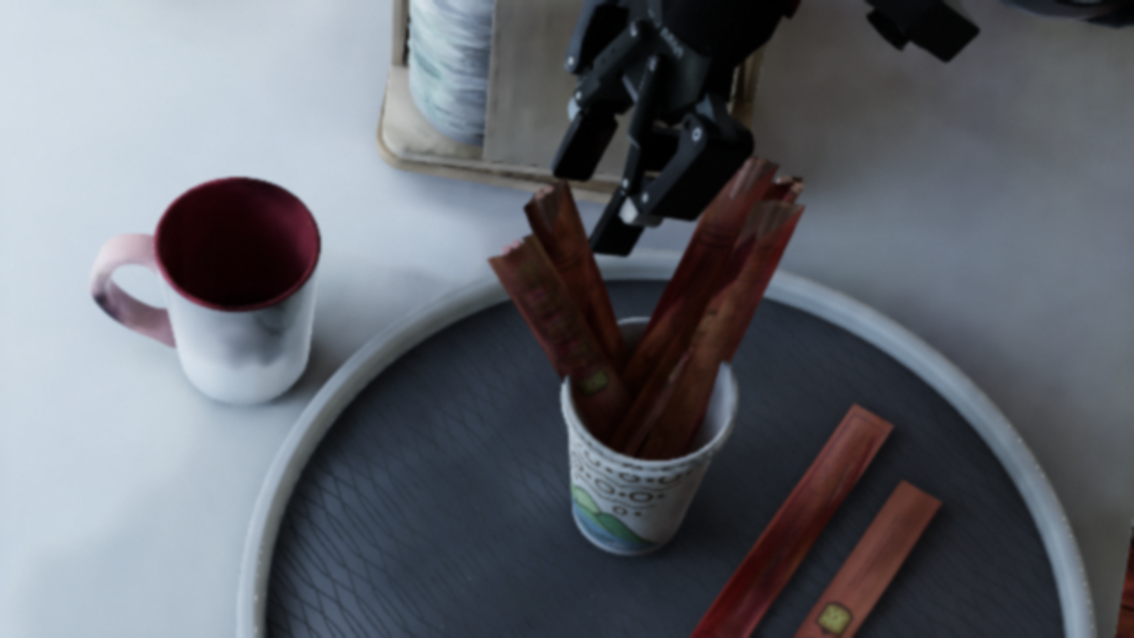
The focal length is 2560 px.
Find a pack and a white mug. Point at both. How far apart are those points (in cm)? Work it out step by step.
Pack: pixel (798, 529), depth ≈ 137.6 cm
White mug: pixel (254, 252), depth ≈ 142.4 cm
Gap across the image ≈ 33.4 cm
Depth gap = 142.4 - 137.6 = 4.8 cm
Straight-line distance = sqrt(gap across the image^2 + depth gap^2) = sqrt(33.4^2 + 4.8^2) = 33.7 cm
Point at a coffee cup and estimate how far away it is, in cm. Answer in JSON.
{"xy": [628, 514], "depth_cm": 131.6}
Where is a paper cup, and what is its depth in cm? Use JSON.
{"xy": [725, 378], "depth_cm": 129.2}
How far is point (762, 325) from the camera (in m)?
1.453
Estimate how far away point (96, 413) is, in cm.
141.7
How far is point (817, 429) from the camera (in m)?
1.418
